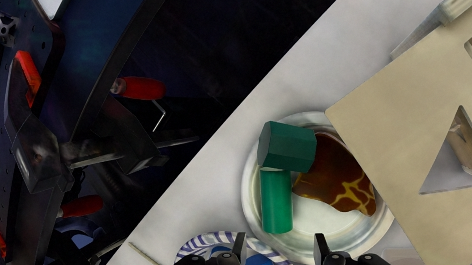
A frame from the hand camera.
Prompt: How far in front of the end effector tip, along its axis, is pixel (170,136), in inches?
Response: 2.8 inches along the approach axis.

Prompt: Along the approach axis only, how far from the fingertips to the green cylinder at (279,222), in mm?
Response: Approx. 47 millimeters.

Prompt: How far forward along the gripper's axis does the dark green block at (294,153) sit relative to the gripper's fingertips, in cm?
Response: 2.7 centimeters along the approach axis.

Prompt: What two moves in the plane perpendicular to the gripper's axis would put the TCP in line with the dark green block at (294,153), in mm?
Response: Shift 11 millimeters right and 66 millimeters up.

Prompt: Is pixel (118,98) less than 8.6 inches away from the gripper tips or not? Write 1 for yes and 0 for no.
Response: 0

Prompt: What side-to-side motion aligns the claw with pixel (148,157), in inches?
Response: Just about 4.1 inches left.

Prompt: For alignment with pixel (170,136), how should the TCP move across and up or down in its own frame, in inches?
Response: Go 4.3 inches left and 2.9 inches up.

